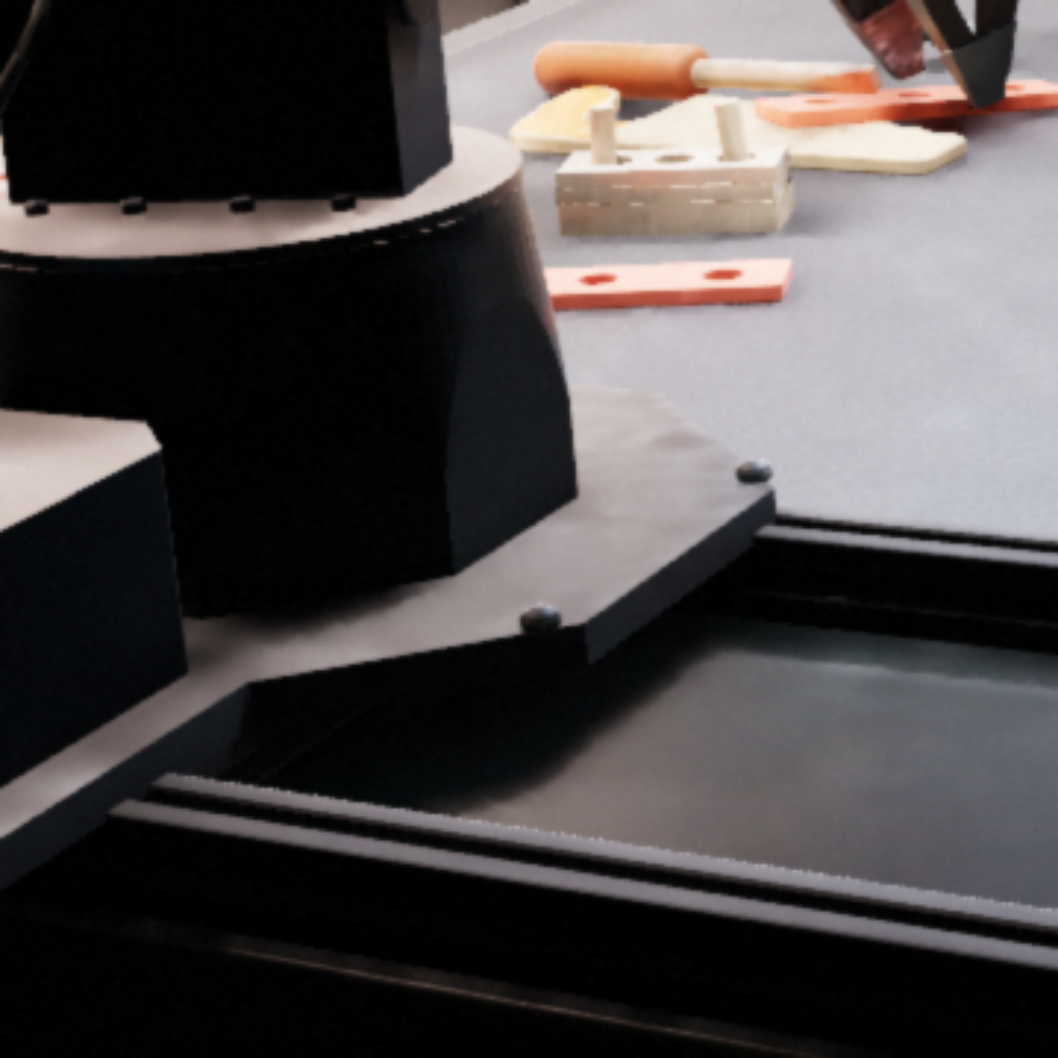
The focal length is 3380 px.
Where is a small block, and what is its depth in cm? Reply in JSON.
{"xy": [768, 210], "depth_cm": 103.0}
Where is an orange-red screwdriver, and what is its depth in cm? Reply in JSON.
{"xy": [615, 72], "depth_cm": 121.8}
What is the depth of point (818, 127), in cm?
113.4
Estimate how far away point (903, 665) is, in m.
0.691
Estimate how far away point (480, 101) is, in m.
1.260
